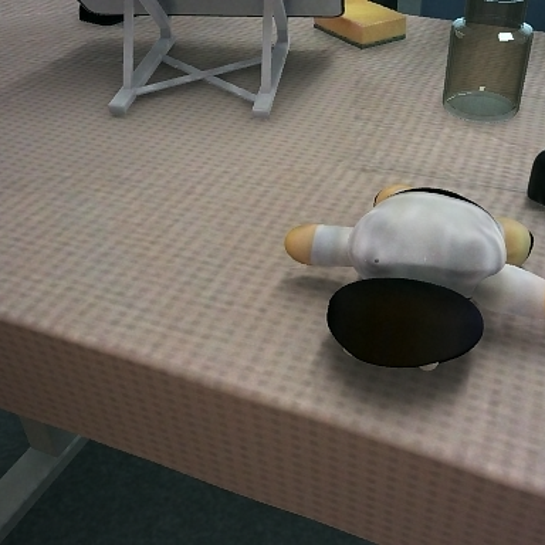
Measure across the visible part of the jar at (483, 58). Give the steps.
Real span ≈ 7.5 cm
Edges: (447, 54), (527, 64)
Apparent span = √((527 - 447)² + (64 - 54)²) = 81 px
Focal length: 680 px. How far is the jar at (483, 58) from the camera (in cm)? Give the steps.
Depth = focal length · real span / apparent span = 680 · 7.5 / 81 = 63.0 cm
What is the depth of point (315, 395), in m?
0.373
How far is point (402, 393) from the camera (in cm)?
37.5
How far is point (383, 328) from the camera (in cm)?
34.4
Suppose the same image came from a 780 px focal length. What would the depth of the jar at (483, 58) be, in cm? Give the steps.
Depth = focal length · real span / apparent span = 780 · 7.5 / 81 = 72.2 cm
